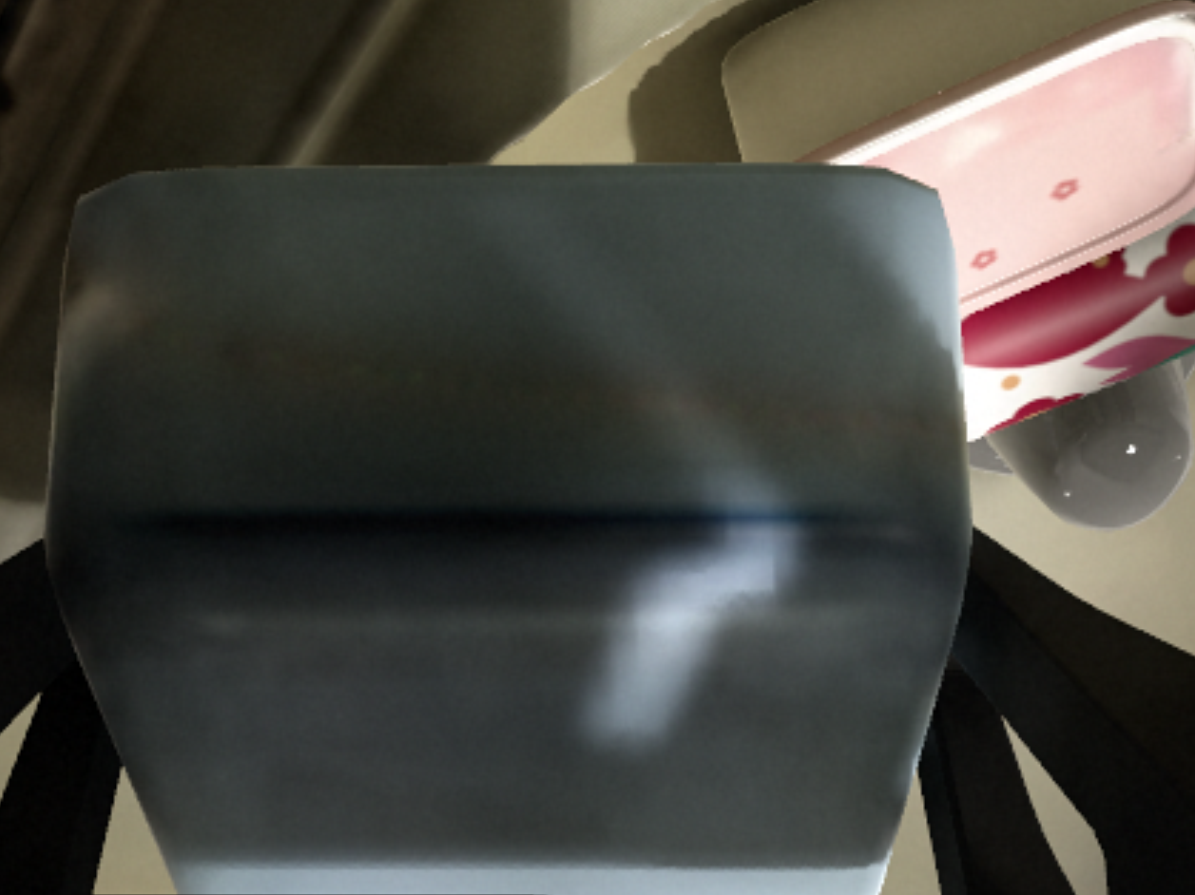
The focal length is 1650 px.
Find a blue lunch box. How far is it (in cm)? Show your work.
Location: (523, 645)
Edges: (42, 534), (971, 534)
Span in pixels = 971 − 42 = 929 px
Real span ≈ 7.1 cm
Depth = focal length × real span ÷ span in pixels = 1650 × 7.1 ÷ 929 = 12.6 cm
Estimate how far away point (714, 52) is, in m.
0.390
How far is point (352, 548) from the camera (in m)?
0.125
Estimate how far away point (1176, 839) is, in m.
0.103
